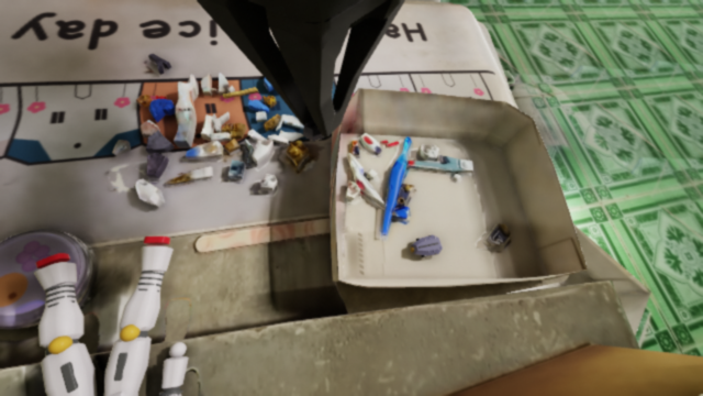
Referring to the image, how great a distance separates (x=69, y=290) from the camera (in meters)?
0.174

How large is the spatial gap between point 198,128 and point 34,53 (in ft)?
0.580

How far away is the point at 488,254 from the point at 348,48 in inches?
8.88

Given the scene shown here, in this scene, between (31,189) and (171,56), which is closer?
(31,189)

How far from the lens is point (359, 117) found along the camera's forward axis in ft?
0.914

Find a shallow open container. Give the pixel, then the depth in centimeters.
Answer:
[500, 179], 30.0 centimeters

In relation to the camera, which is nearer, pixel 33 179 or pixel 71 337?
pixel 71 337

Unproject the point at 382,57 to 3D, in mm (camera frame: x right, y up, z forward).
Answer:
(39, 172, 343)

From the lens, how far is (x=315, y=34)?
81 millimetres

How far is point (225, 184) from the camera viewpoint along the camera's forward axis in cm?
25.4

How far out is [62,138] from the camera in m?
0.247

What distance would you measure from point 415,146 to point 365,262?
0.446 feet

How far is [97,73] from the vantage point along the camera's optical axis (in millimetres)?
275

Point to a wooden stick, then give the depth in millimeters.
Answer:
[244, 237], 239 millimeters

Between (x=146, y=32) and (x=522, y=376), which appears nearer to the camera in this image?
(x=522, y=376)

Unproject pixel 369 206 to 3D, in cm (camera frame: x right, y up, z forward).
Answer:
(1.7, -0.8, 26.6)

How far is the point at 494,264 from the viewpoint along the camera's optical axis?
264 millimetres

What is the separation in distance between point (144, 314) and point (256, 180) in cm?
13.0

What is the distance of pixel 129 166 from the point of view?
24.7 centimetres
